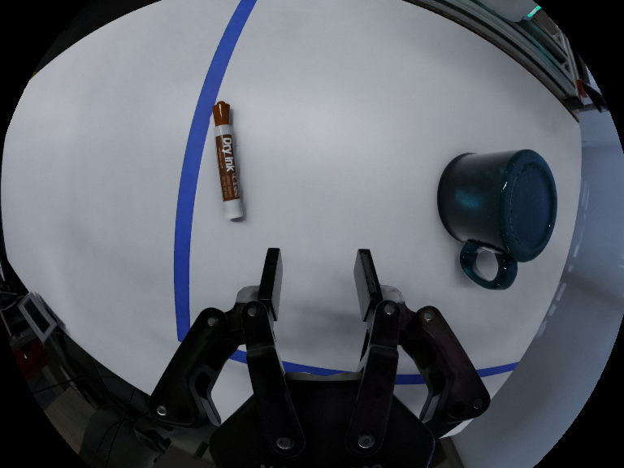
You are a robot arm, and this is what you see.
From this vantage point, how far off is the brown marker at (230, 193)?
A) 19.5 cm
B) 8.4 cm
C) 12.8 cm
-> A) 19.5 cm
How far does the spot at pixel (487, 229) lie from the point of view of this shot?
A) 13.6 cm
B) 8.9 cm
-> A) 13.6 cm
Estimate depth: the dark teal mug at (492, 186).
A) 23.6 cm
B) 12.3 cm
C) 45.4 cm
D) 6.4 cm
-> B) 12.3 cm
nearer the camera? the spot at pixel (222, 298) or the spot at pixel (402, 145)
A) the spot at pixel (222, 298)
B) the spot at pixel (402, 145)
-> B) the spot at pixel (402, 145)
